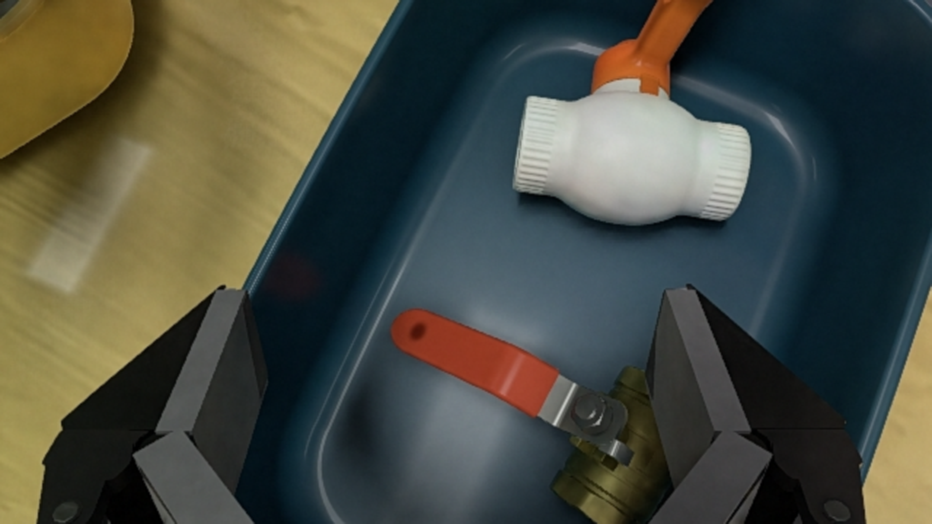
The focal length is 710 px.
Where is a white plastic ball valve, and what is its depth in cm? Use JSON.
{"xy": [661, 153], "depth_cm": 21.8}
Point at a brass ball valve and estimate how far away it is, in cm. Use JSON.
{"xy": [605, 479], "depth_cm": 20.9}
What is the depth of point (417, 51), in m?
0.228
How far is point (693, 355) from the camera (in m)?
0.129
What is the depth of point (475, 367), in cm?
22.2
